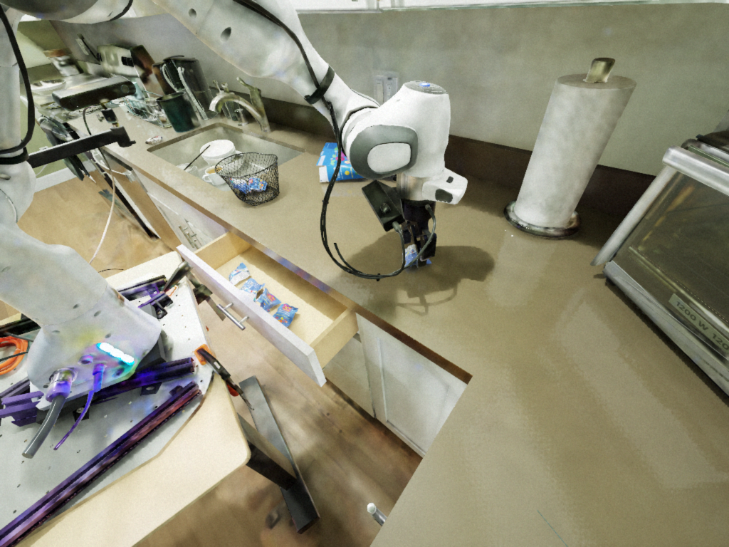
> Depth estimate for the black mesh bin at x=247, y=201, please.
1: 93.3 centimetres 2: 197.9 centimetres
1
> depth from camera for the paper towel holder at x=551, y=232
1: 129.7 centimetres 2: 70.6 centimetres
2
> In terms of depth, which comes first from the camera: the spot at x=475, y=102 or the white paper towel roll at x=599, y=105?
1: the white paper towel roll at x=599, y=105 2: the spot at x=475, y=102
1
> distance camera the spot at x=381, y=243
1: 75.7 centimetres 2: 45.1 centimetres
1
> Looking at this photo, what's the depth of the dark cylindrical container at x=173, y=105?
1: 44.3 centimetres 2: 252.3 centimetres 3: 79.1 centimetres 4: 141.2 centimetres
4
> So how far away from us is the spot at x=381, y=231 in this picture?
1: 79.4 centimetres 2: 17.7 centimetres 3: 168.2 centimetres 4: 37.5 centimetres
1
